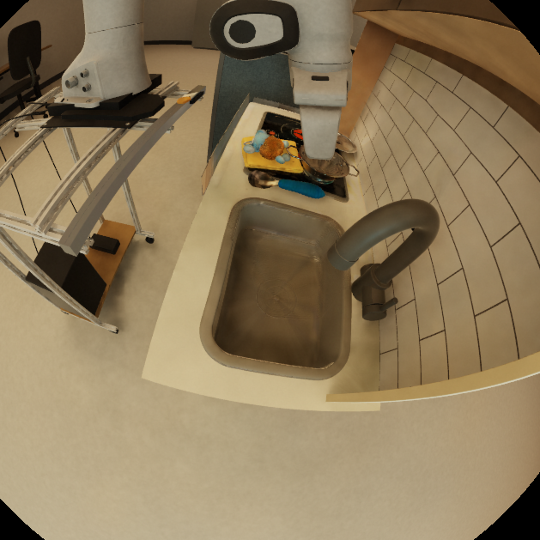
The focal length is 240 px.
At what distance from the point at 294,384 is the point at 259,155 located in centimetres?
36.7

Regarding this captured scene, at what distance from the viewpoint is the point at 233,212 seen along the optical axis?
328 mm

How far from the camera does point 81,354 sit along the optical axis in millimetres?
708

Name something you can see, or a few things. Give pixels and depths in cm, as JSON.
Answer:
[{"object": "blue handled metal utensil", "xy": [308, 190], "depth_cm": 37.4}, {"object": "light blue plush toy", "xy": [270, 143], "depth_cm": 37.6}, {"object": "tap lever", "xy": [377, 312], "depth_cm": 26.2}, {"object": "cupboard door", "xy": [360, 9], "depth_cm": 22.0}, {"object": "yellow folded cloth", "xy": [254, 161], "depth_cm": 38.7}, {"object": "silver strainer", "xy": [321, 167], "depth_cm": 43.0}]

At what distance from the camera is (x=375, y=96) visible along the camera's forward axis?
0.41 meters

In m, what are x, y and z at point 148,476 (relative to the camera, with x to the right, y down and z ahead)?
(-0.430, 0.761, 0.567)

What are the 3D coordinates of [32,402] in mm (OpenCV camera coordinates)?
(-967, 561, 530)

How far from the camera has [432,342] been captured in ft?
0.66

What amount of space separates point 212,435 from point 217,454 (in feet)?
0.26

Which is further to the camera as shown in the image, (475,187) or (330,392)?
(330,392)

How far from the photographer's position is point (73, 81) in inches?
9.11

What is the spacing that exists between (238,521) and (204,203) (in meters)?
1.07

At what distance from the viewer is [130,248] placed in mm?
978

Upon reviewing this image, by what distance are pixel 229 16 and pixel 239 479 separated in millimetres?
1164

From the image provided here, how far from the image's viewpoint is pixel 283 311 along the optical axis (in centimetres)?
35.4

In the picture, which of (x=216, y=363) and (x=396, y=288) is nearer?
(x=216, y=363)

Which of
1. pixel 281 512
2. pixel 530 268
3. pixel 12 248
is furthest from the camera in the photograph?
pixel 281 512

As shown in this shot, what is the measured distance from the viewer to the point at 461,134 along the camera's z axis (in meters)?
0.18
